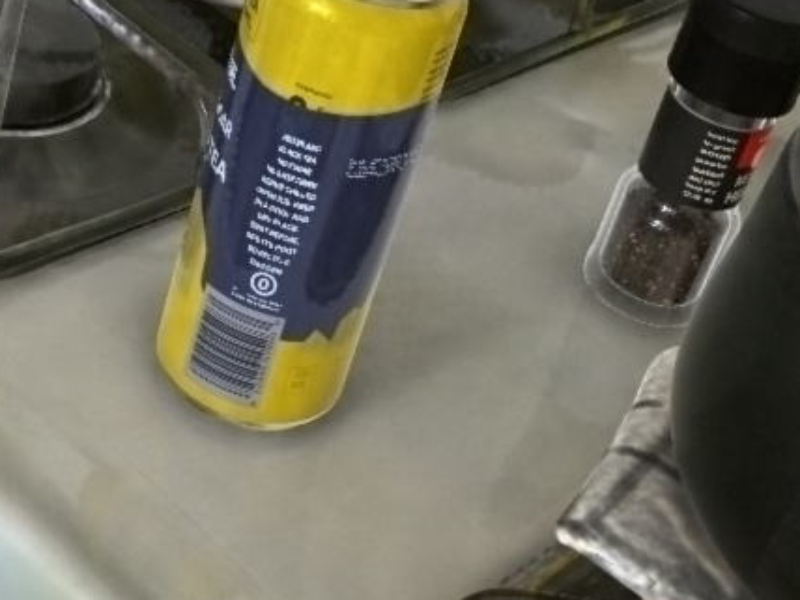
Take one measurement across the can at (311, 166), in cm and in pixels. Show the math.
Physical size ~ 5.6 cm
Opposite edges: (209, 133), (405, 197)
Size in the image = sqrt((405 - 209)**2 + (197 - 133)**2) = 206 px
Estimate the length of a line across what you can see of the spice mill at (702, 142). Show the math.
Physical size ~ 3.5 cm
Opposite edges: (654, 121), (756, 166)
Size in the image = sqrt((756 - 654)**2 + (166 - 121)**2) = 111 px
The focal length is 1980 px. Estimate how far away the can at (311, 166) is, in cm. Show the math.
Distance from the camera = focal length * physical size / size in the image = 1980 * 5.6 / 206 = 53.8 cm
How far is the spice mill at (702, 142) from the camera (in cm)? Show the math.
Distance from the camera = focal length * physical size / size in the image = 1980 * 3.5 / 111 = 62.4 cm
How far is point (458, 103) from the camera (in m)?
0.756
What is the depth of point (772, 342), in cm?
44.9
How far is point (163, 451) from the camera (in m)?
0.558
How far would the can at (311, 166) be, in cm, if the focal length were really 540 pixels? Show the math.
Distance from the camera = focal length * physical size / size in the image = 540 * 5.6 / 206 = 14.7 cm
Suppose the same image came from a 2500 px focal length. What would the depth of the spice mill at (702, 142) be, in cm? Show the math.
Distance from the camera = focal length * physical size / size in the image = 2500 * 3.5 / 111 = 78.8 cm
